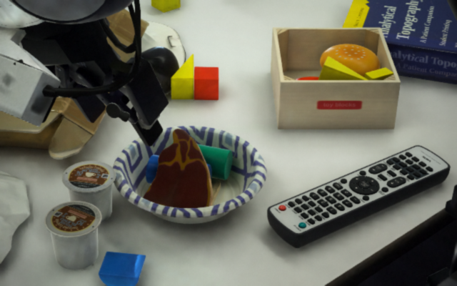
Give me the longest visible dimension of the white container @ 76,242. Round it. Say it as you would aloud. -> six centimetres
In this image, is the white container @ 76,242 narrower than 6 centimetres? -> yes
Which one is deeper in the image, the red block @ 206,84 or the remote control? -> the red block
How wide do my fingers need to spread to hold the red block @ 206,84? Round it. Say it as you would aloud. -> three centimetres
Which object, the white container @ 76,242 or the yellow block @ 185,79, has more distance to the camera? -> the yellow block
